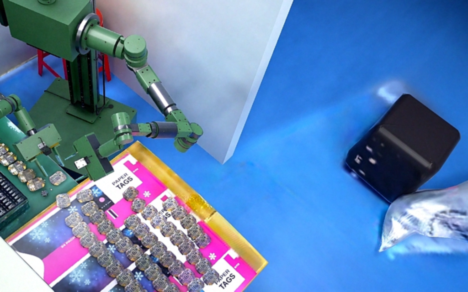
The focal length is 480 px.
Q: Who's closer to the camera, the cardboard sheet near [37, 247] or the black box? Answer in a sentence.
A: Measured from the camera, the closer of the cardboard sheet near [37, 247] and the black box is the cardboard sheet.
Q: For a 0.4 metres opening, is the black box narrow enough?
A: No
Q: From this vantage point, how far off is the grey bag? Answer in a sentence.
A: Measured from the camera, the grey bag is 2.82 metres away.
